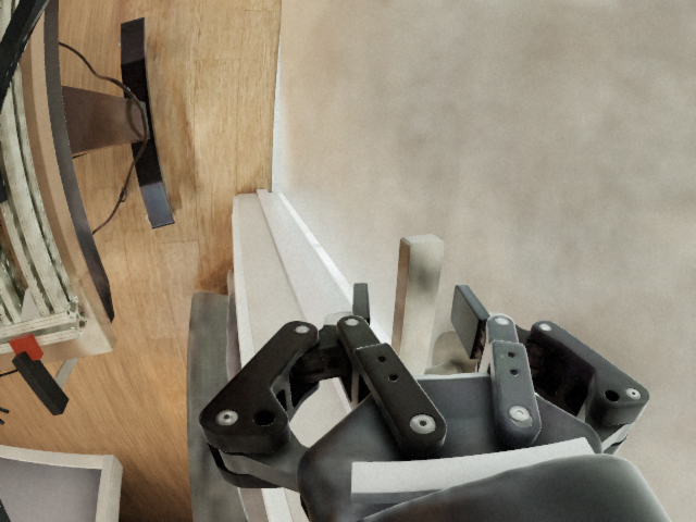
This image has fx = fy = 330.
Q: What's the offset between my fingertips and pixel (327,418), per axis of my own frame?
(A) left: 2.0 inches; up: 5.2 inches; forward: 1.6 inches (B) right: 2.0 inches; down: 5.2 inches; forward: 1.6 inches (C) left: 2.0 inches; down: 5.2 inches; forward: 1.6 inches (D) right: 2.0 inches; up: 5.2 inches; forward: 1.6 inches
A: C
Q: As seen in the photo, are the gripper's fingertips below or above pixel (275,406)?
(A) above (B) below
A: A
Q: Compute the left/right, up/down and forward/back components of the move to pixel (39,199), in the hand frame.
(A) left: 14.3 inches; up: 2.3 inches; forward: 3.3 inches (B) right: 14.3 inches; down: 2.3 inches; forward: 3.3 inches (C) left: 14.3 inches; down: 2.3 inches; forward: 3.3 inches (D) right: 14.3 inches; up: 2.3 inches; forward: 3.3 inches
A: A
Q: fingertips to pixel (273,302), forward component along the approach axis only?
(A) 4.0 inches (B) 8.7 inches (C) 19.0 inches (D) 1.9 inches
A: B
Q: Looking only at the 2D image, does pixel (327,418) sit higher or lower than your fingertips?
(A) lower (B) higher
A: A
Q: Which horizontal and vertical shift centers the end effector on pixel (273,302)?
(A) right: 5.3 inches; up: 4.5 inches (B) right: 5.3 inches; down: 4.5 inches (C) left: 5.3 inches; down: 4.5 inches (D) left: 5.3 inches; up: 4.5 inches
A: C
